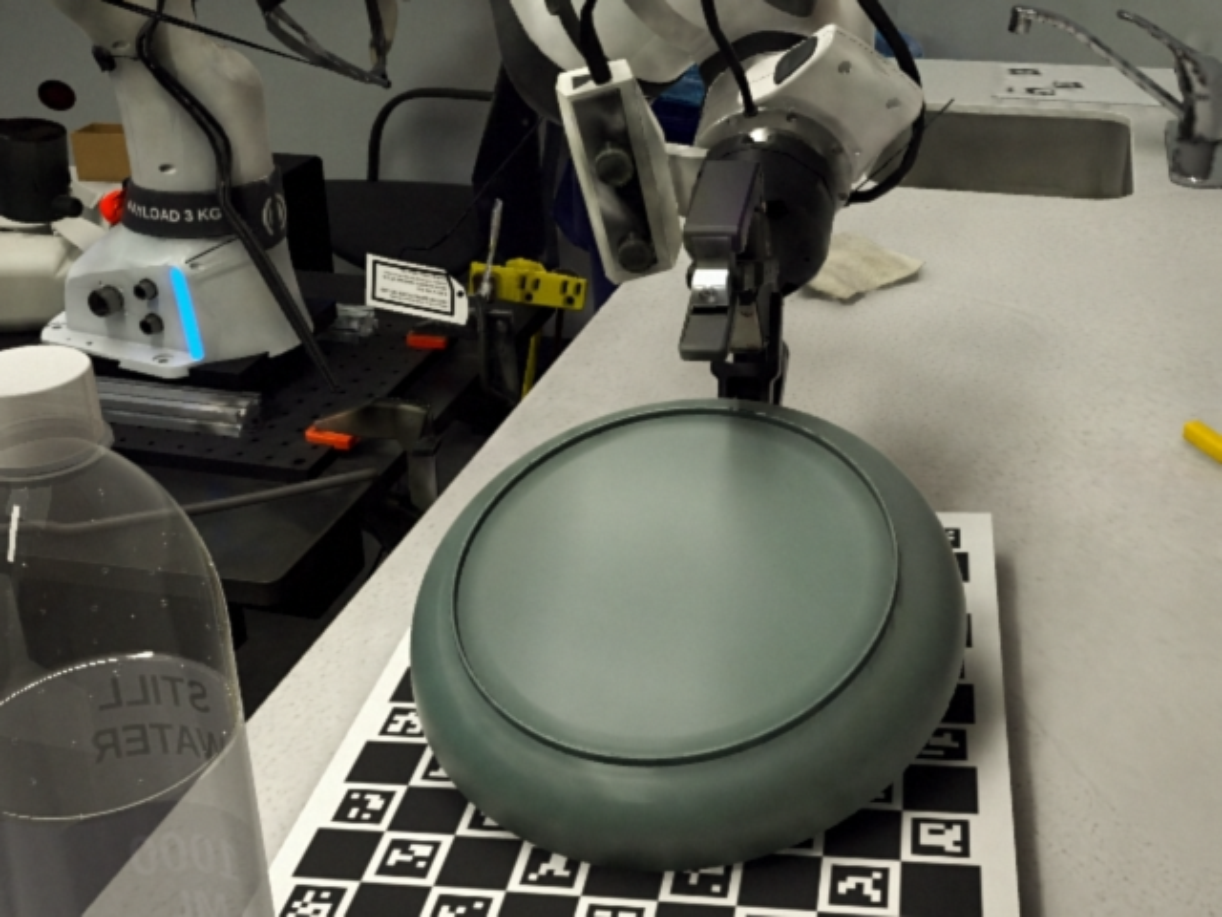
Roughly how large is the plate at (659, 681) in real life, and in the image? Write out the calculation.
Real span ≈ 23.6 cm
Edges: (414, 702), (958, 566)
Apparent span = sqrt((958 - 414)^2 + (702 - 566)^2) = 561 px
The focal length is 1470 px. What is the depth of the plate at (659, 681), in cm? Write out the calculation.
Depth = focal length * real span / apparent span = 1470 * 23.6 / 561 = 61.8 cm
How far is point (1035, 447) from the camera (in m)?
0.946
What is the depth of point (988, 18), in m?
2.401
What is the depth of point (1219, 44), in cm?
201.9
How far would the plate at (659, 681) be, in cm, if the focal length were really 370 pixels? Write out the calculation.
Depth = focal length * real span / apparent span = 370 * 23.6 / 561 = 15.6 cm
